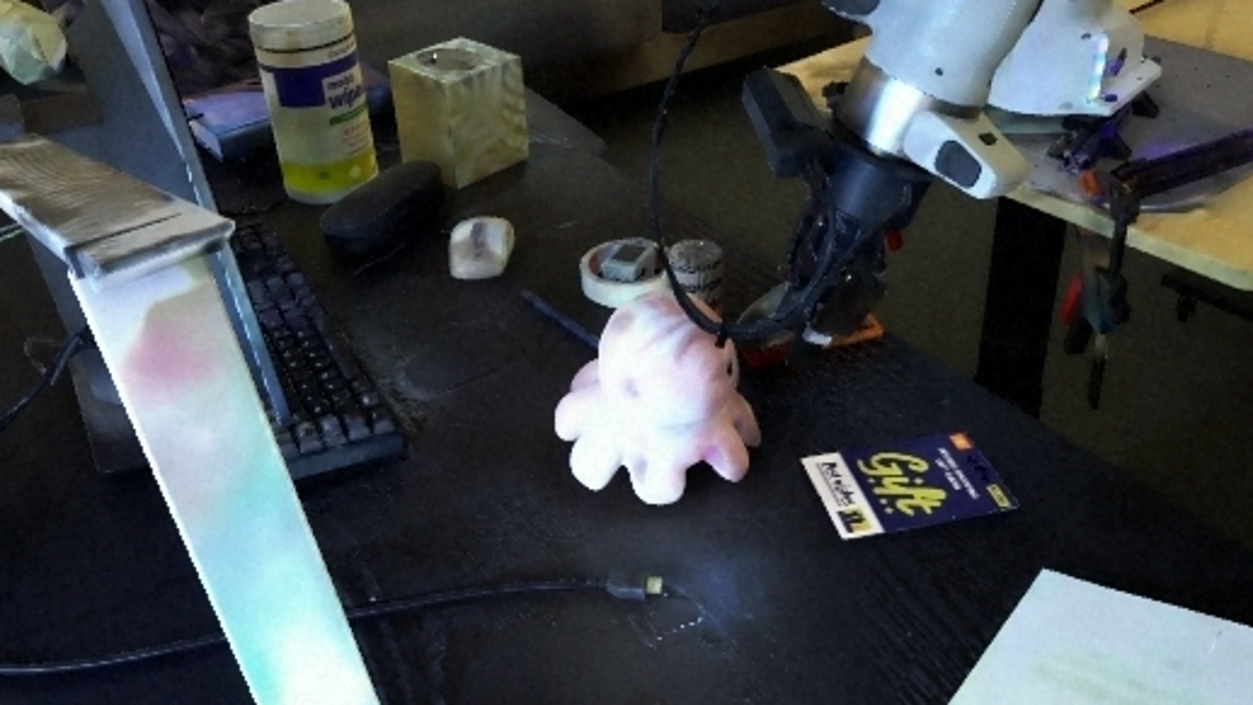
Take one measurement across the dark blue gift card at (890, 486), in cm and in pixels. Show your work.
True size ≈ 13.4 cm
Endpoints: (821, 500), (993, 468)
Apparent size = √((993 - 821)² + (500 - 468)²) = 175 px
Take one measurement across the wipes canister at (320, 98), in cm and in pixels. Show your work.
True size ≈ 10.4 cm
Endpoints: (269, 109), (363, 90)
Apparent size = √((363 - 269)² + (109 - 90)²) = 96 px
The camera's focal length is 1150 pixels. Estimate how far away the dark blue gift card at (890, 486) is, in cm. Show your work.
Distance from the camera = focal length × true size / apparent size = 1150 × 13.4 / 175 = 88.1 cm
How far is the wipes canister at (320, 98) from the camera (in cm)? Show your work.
Distance from the camera = focal length × true size / apparent size = 1150 × 10.4 / 96 = 124.6 cm
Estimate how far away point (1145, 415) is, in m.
2.05
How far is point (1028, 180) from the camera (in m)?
1.19
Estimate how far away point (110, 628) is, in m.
0.77
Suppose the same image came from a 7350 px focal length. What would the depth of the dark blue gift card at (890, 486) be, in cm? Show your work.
Distance from the camera = focal length × true size / apparent size = 7350 × 13.4 / 175 = 562.8 cm
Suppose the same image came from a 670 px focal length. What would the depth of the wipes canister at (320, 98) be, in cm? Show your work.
Distance from the camera = focal length × true size / apparent size = 670 × 10.4 / 96 = 72.6 cm
